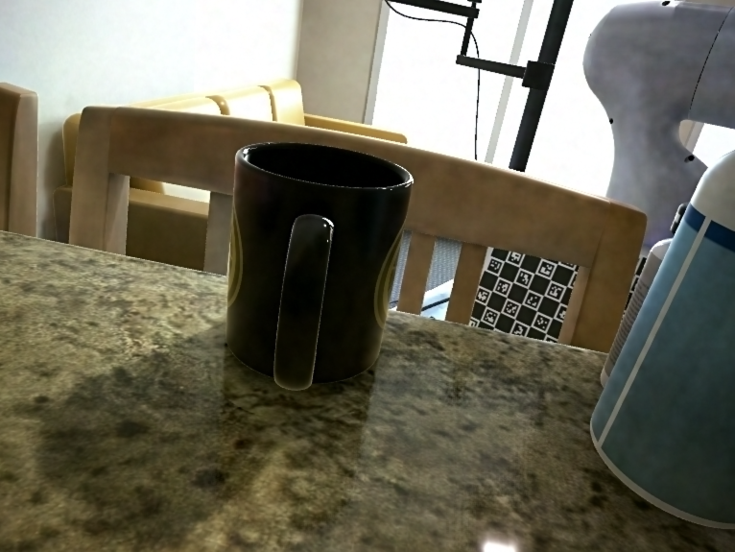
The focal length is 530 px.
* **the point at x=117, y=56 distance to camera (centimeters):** 143.3
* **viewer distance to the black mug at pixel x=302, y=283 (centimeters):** 19.5
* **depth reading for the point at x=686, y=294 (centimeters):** 17.5
